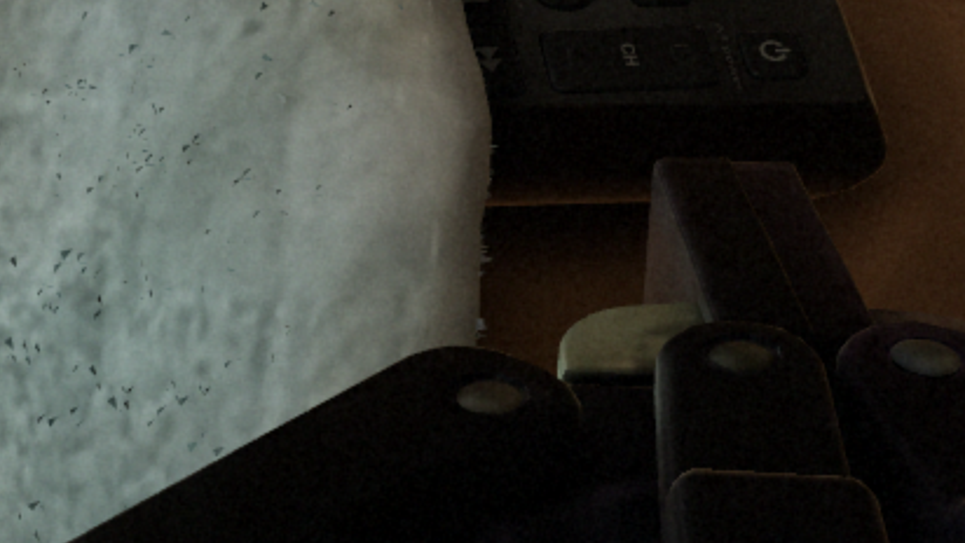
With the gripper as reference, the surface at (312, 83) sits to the left.
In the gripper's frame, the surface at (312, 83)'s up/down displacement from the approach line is 0.008 meters up.
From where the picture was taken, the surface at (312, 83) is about 0.192 meters away.
